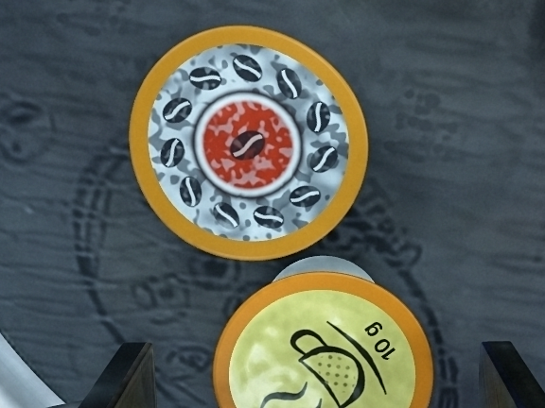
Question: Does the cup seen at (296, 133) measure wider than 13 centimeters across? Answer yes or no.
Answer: No

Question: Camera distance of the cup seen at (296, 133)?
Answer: 15.9 centimeters

